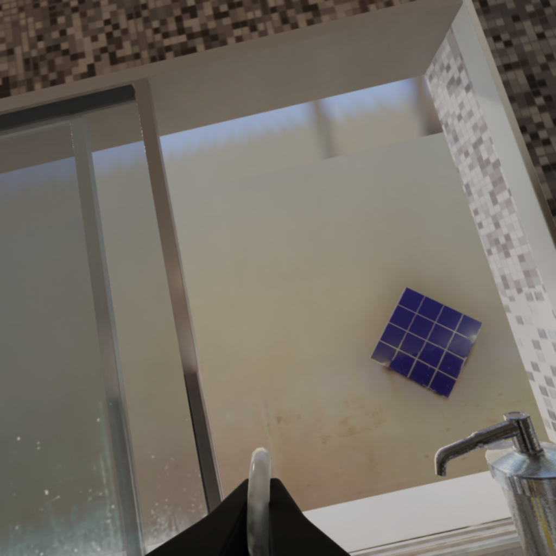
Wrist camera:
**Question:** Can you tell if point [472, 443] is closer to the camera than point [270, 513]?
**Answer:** No.

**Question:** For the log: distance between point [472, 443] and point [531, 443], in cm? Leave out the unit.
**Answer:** 5.5

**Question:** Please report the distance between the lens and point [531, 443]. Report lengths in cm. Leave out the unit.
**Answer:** 28.6

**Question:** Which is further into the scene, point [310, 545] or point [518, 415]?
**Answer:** point [518, 415]

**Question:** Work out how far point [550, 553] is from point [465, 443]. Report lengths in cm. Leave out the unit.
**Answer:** 10.7

